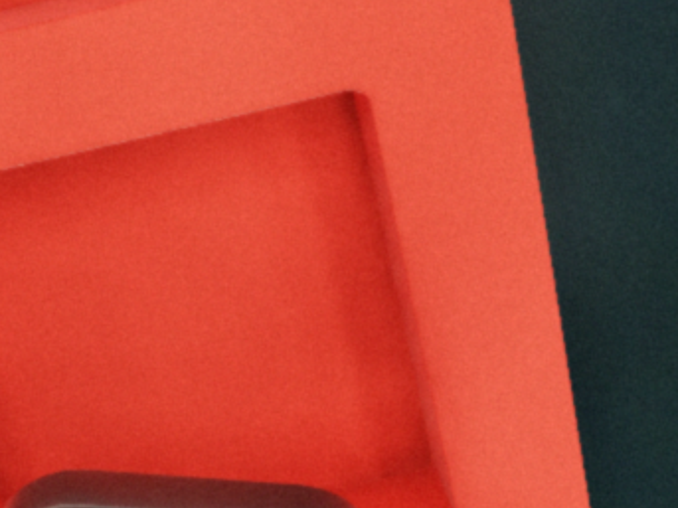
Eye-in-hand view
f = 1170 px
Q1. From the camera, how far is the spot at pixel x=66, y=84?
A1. Depth: 10.7 cm.

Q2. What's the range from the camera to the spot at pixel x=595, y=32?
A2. The spot at pixel x=595, y=32 sits about 13.8 cm away.

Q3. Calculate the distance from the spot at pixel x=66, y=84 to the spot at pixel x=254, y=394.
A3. Just about 4.6 cm.

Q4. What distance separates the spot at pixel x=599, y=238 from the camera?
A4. Estimated at 14.8 cm.

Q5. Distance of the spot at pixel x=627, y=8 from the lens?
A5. 13.7 cm, roughly.

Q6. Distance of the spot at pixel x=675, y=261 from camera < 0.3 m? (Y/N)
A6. Y

